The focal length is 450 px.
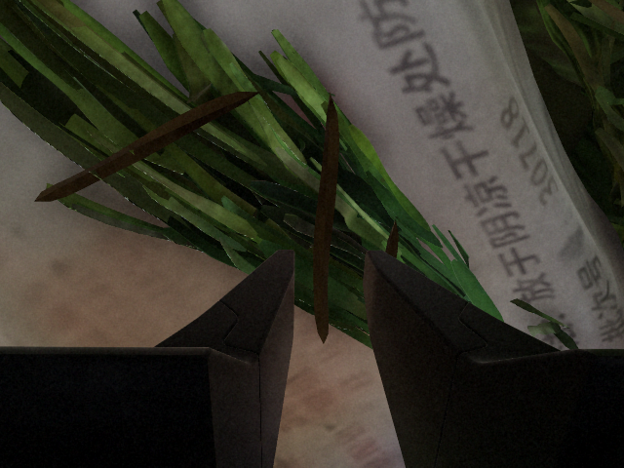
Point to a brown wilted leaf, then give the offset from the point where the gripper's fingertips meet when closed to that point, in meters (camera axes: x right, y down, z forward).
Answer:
[320,277], offset (-0.002, 0.004, 0.025)

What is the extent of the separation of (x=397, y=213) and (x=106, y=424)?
129 millimetres

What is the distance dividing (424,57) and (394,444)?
17.1 centimetres

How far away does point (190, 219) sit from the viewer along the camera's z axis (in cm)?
13.1

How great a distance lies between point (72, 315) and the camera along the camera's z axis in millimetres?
172

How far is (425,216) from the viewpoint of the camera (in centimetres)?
15.9

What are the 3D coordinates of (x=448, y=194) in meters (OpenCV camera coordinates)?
(0.047, -0.014, 0.156)

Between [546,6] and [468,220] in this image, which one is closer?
[468,220]

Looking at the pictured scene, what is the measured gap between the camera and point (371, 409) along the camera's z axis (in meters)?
0.201

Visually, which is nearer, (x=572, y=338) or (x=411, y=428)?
(x=411, y=428)

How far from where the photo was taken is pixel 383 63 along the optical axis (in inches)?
5.39

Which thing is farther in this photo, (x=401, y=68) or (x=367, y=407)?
(x=367, y=407)

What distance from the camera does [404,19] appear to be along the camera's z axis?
0.432 feet

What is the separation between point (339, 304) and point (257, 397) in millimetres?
103

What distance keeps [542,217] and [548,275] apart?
0.024 metres

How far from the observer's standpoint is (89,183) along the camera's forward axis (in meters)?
0.121

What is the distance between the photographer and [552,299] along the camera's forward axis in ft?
0.575

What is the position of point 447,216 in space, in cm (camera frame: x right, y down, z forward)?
(4.7, -0.6, 15.9)
